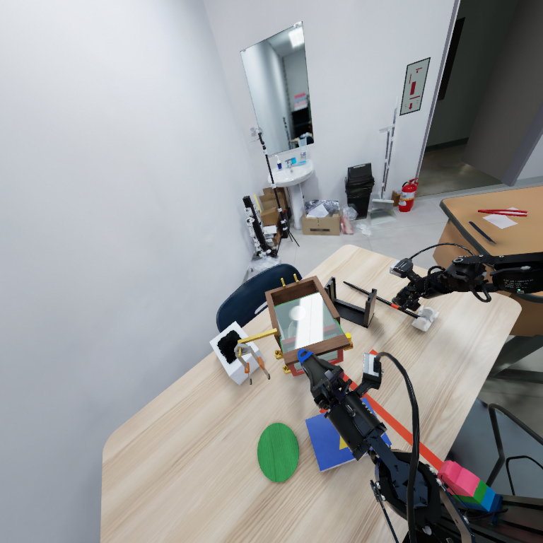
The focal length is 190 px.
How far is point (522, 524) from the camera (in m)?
0.243
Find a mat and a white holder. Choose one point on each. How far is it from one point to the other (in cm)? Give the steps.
Mat: at (285, 448), depth ≈ 44.9 cm
White holder: at (423, 324), depth ≈ 53.8 cm
Gap across the image ≈ 49.2 cm
Depth gap = 53.8 - 44.9 = 8.9 cm
Total distance = √(gap across the image² + depth gap²) = √(49.2² + 8.9²) = 50.0 cm
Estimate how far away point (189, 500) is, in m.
0.430
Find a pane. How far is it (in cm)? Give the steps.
Location: (300, 327)
Edges: (280, 335), (334, 318)
Span in pixels = √((334 - 280)² + (335 - 318)²) = 57 px
True span ≈ 12.3 cm
Distance = focal length · true span / span in pixels = 190 · 12.3 / 57 = 41.0 cm
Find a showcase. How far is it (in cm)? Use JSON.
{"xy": [292, 292], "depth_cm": 52.2}
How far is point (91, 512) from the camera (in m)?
0.704
